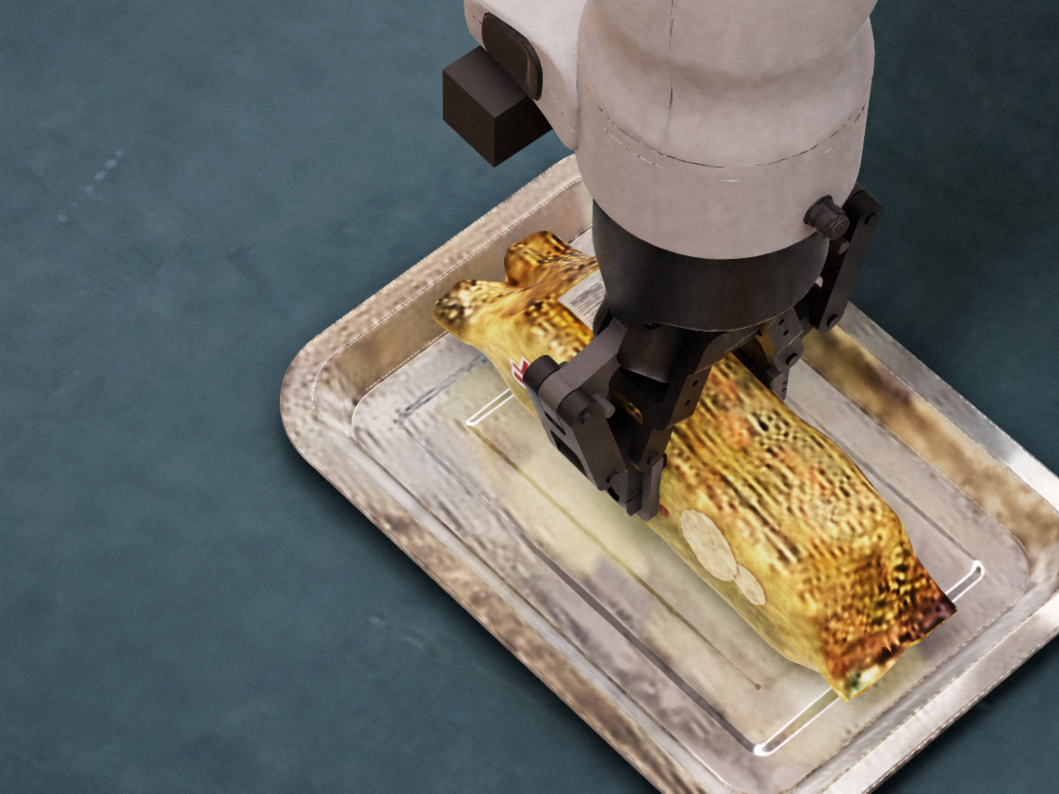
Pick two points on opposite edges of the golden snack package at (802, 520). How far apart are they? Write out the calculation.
Real span ≈ 6.4 cm
Endpoints: (725, 599), (857, 465)
Span in the image = sqrt((857 - 725)^2 + (599 - 465)^2) = 188 px
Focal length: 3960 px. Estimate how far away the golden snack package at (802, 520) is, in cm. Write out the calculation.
Distance from the camera = focal length * real span / span in the image = 3960 * 6.4 / 188 = 134.8 cm
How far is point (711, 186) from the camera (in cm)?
115.7
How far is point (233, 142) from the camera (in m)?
1.455
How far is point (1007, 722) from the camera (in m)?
1.323
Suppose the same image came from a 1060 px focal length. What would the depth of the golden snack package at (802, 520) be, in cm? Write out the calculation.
Distance from the camera = focal length * real span / span in the image = 1060 * 6.4 / 188 = 36.1 cm
